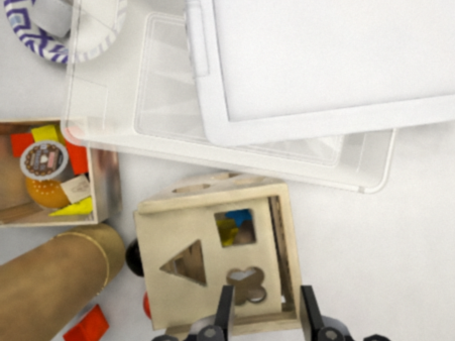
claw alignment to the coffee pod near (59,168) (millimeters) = left 246 / up 64
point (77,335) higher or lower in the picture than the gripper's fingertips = lower
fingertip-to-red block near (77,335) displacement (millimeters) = left 252 / down 167 / forward 170
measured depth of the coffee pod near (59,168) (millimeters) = 311
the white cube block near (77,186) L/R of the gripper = left
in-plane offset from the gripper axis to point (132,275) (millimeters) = left 194 / down 106
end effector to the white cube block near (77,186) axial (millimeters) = 175
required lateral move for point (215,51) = left
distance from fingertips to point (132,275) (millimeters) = 305
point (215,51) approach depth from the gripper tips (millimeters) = 83
